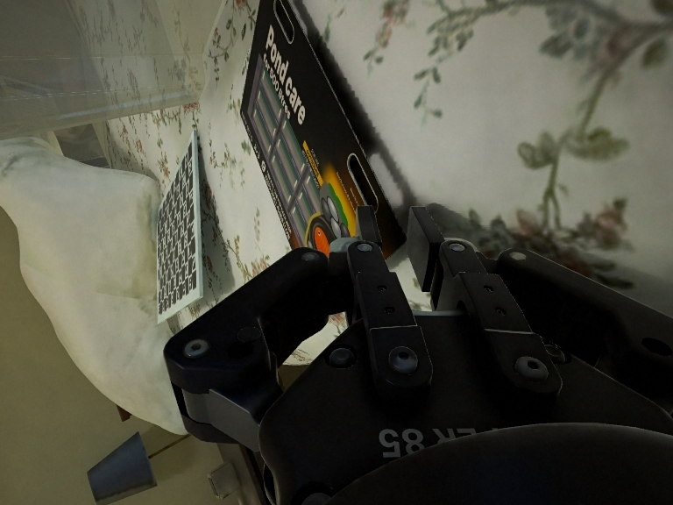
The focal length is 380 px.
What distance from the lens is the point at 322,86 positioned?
197 mm

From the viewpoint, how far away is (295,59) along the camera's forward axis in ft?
0.712

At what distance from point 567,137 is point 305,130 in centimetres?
14.1

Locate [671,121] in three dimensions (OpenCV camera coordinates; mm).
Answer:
(93, -37, 106)

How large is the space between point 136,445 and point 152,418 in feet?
2.372

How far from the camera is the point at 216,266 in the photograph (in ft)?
1.632

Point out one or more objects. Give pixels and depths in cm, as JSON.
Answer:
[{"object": "small white cube", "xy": [219, 476], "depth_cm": 155.7}, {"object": "bedside lamp", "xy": [120, 473], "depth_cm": 137.1}, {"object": "black package", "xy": [315, 183], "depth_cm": 22.7}, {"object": "checkered board", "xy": [183, 245], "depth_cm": 48.3}]

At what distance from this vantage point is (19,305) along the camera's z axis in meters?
1.457

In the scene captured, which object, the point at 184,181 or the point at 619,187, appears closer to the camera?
the point at 619,187

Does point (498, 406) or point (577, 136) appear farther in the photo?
point (577, 136)

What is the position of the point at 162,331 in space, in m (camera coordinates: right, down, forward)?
(-0.379, 0.173, 0.826)

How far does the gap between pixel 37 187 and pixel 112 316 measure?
27.1 cm

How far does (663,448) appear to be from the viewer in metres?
0.040

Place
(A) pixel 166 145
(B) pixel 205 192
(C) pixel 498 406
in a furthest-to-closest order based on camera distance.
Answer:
(A) pixel 166 145, (B) pixel 205 192, (C) pixel 498 406

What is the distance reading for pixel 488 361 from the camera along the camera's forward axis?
83mm

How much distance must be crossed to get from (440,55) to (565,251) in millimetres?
92

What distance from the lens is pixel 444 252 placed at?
12.5 cm

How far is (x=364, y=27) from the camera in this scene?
183 mm
